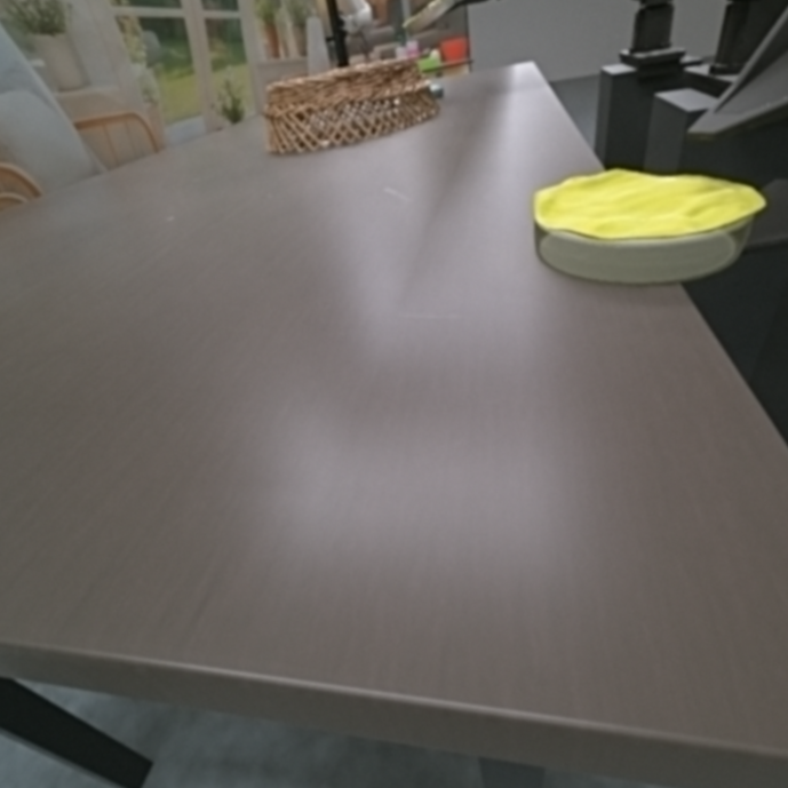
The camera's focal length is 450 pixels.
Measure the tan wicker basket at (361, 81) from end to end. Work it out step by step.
Real size ≈ 24.9 cm
Endpoints: (265, 122), (431, 89)
Apparent size = sqrt((431 - 265)^2 + (122 - 89)^2) = 169 px
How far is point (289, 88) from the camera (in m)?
0.575
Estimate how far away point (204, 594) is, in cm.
10.2
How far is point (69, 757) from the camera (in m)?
0.581
